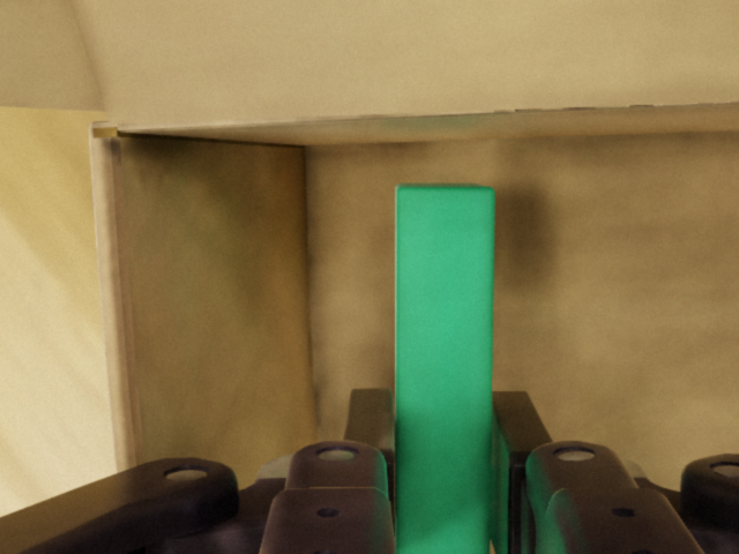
sensor-to-spot at pixel [599, 339] distance (centimeters): 18.0
the green block at [438, 369] depth estimate (centimeters): 13.8
closer to camera (the spot at pixel [20, 287] vs the spot at pixel [124, 341]): spot at pixel [124, 341]
viewer distance to the spot at pixel [200, 237] (centimeters): 15.9
